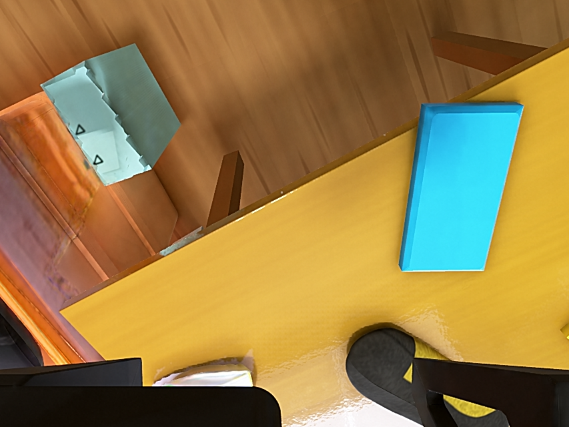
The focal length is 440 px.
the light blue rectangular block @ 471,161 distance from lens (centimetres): 31.4
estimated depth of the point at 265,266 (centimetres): 36.0
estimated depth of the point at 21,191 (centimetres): 44.0
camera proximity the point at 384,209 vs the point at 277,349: point at 384,209
